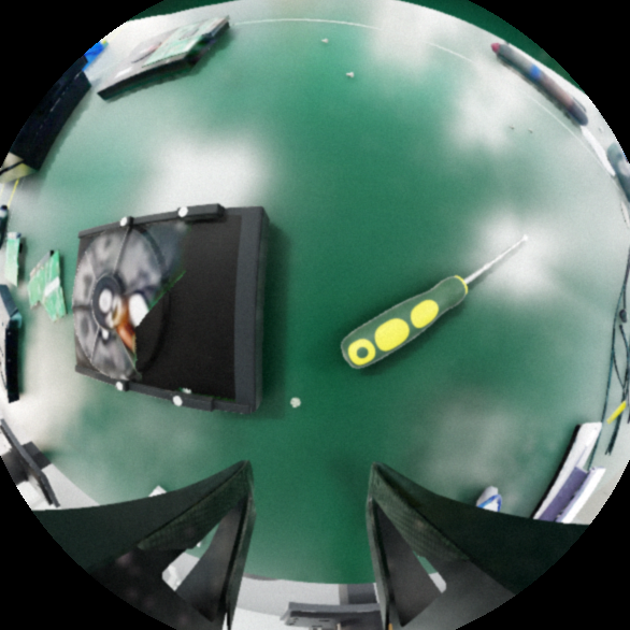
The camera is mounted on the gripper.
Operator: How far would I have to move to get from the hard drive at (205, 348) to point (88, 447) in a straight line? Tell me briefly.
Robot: roughly 20.9 cm
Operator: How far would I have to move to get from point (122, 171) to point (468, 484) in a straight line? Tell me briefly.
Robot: roughly 37.9 cm
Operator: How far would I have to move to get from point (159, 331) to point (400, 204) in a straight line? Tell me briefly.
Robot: roughly 15.1 cm
